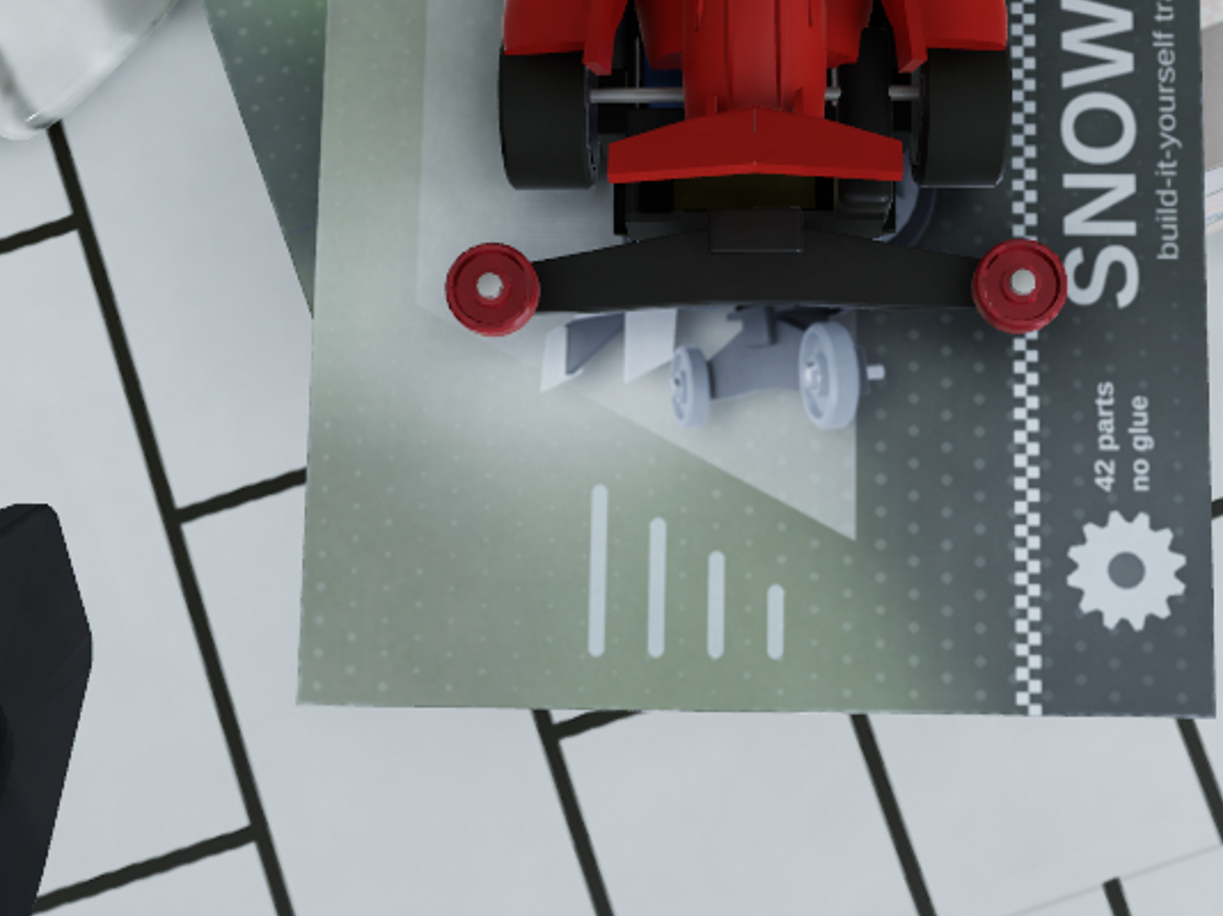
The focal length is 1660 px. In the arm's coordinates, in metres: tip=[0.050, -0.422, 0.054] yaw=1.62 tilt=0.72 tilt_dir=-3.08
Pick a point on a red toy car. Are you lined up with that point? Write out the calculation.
Red toy car: at (740, 262)
Spot straight below the gripper: (719, 621)
Offset right in the image ≈ 0.004 m
Offset up in the image ≈ 0.052 m
Image right, in the arm's axes = (cos(yaw), sin(yaw)) = (cos(1.62), sin(1.62)) = (-0.049, 0.999)
Image up, in the arm's axes = (-sin(yaw), cos(yaw)) = (-0.999, -0.049)
Move = offset right * image right + offset up * image up = 0.004 * (-0.049, 0.999) + 0.052 * (-0.999, -0.049) = (-0.052, 0.001) m
Target = tip + move = (0.050, -0.422) + (-0.052, 0.001) = (-0.002, -0.421) m
Distance to move = sqrt((-0.052)^2 + 0.001^2) = 0.052 m
Lined up (within 0.02 m)? 0.052 >= 0.02, so no
